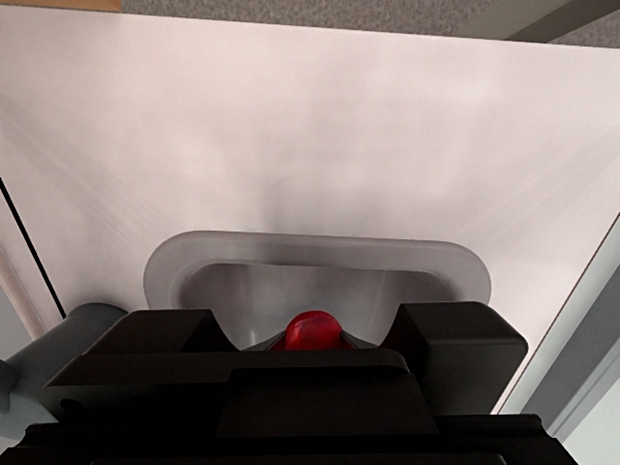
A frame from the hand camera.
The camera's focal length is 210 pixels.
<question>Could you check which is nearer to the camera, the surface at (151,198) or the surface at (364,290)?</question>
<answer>The surface at (151,198) is nearer.</answer>
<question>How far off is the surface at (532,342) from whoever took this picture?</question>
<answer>Close to 124 millimeters.</answer>
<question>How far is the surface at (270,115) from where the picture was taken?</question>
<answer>I'd say 80 millimeters.</answer>
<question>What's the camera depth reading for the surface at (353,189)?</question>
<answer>About 90 millimeters.</answer>
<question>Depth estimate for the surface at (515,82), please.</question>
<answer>Depth: 77 millimeters.</answer>
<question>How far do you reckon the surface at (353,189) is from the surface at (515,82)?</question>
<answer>I get 70 millimeters.</answer>
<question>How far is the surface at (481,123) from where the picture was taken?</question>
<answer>The surface at (481,123) sits about 81 millimeters away.</answer>
